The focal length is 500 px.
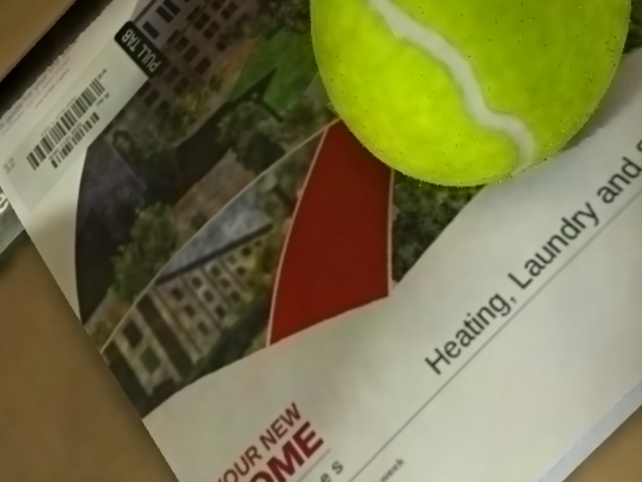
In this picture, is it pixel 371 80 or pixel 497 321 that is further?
pixel 497 321

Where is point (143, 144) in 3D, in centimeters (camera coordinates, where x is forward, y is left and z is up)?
(20.5, 6.0, 3.2)

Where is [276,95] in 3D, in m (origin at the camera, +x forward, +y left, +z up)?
(0.182, 0.012, 0.046)

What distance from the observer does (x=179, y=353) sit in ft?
0.54

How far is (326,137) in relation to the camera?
6.54 inches

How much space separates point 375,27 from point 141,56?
155 millimetres

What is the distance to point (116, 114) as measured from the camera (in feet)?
0.72

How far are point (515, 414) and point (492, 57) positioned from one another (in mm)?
79

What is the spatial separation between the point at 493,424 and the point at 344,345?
47 millimetres

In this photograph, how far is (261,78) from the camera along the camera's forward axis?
18.8 cm

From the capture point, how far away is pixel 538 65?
0.279ft

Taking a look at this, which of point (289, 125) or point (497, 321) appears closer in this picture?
point (497, 321)

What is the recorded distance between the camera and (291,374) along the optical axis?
144 mm

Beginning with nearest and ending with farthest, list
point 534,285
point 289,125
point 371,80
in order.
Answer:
point 371,80 → point 534,285 → point 289,125

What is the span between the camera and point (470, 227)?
132 mm

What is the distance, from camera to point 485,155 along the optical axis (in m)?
0.10

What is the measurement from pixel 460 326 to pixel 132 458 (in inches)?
4.58

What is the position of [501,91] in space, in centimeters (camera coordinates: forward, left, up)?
(8.7, -3.2, 2.6)

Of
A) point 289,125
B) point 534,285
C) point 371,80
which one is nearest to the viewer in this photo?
point 371,80

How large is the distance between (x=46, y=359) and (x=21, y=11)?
13.1 cm

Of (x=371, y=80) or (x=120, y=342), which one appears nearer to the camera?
(x=371, y=80)

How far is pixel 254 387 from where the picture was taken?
14.8cm

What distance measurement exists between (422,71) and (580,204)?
2.37 inches
